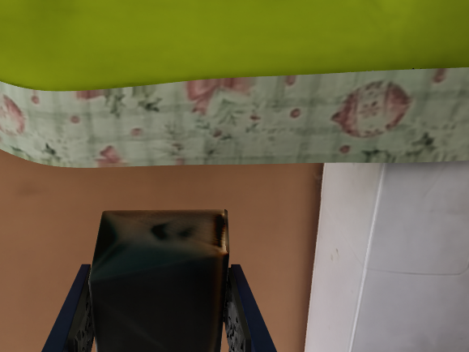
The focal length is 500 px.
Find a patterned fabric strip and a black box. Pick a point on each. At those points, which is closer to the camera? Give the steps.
Patterned fabric strip: at (90, 122), depth: about 21.0 cm
Black box: at (155, 276), depth: about 18.0 cm
Comparison: 18.0 < 21.0
Answer: black box
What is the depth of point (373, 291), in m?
0.253
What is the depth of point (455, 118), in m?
0.192
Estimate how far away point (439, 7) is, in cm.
17.2
